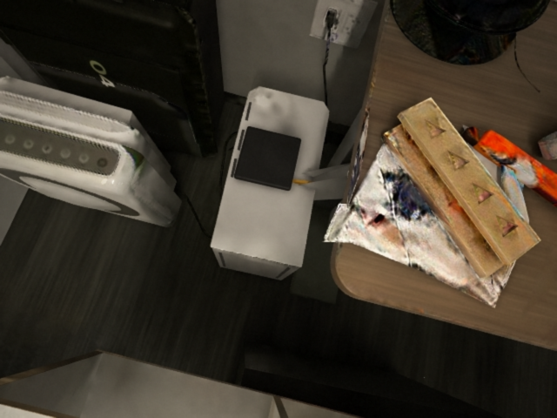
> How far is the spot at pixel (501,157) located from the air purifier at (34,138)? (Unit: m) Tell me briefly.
Somewhere around 0.827m.
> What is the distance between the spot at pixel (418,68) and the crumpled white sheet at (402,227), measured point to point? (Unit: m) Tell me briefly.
I get 0.242m.
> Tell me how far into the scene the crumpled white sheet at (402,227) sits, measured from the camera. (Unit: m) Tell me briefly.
I'd say 0.445m.
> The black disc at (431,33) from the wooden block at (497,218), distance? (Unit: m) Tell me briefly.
About 0.296m, straight-line.
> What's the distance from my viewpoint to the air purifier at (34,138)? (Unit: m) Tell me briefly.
I'd say 0.721m.
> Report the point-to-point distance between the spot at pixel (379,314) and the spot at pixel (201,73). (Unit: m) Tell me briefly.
Straight line: 0.907m.
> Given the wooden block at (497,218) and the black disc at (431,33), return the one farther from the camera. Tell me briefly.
That's the black disc.
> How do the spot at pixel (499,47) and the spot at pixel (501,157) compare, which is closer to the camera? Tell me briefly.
The closer one is the spot at pixel (501,157).
